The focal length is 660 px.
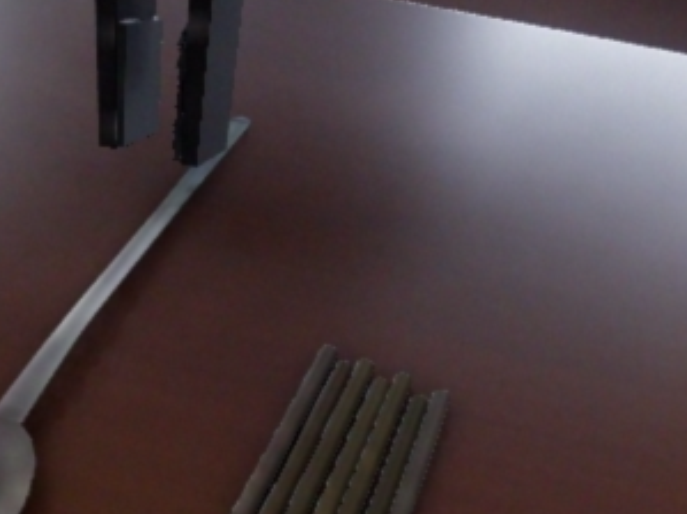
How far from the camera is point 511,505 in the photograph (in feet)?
0.65

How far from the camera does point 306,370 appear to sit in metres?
0.23

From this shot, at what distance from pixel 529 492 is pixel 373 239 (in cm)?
11.8

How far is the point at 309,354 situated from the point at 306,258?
4.7cm

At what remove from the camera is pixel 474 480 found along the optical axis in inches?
8.00

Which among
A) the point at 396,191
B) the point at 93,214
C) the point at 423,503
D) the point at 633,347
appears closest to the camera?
the point at 423,503

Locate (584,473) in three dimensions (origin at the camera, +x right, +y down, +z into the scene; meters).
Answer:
(0.077, 0.069, 0.206)

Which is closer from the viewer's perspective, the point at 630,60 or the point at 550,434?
the point at 550,434

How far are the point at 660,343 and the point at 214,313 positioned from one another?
16.8 cm

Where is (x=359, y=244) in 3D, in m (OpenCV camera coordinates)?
(0.007, -0.005, 0.274)

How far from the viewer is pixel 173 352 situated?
232 mm

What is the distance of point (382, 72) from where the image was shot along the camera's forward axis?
37.4 cm

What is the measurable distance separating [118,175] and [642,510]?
0.24 meters

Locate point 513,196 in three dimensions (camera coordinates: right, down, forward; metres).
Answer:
(0.080, -0.028, 0.301)

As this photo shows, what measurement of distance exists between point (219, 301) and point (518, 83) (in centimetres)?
22.7

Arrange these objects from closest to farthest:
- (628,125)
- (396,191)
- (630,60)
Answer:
(396,191), (628,125), (630,60)

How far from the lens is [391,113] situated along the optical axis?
0.34 m

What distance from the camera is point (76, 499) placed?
19.6cm

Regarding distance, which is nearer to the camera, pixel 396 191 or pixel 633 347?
pixel 633 347

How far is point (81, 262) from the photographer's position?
259 mm

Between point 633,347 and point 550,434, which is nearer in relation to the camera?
point 550,434

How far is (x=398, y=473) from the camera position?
0.649 feet

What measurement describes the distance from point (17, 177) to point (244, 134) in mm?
100
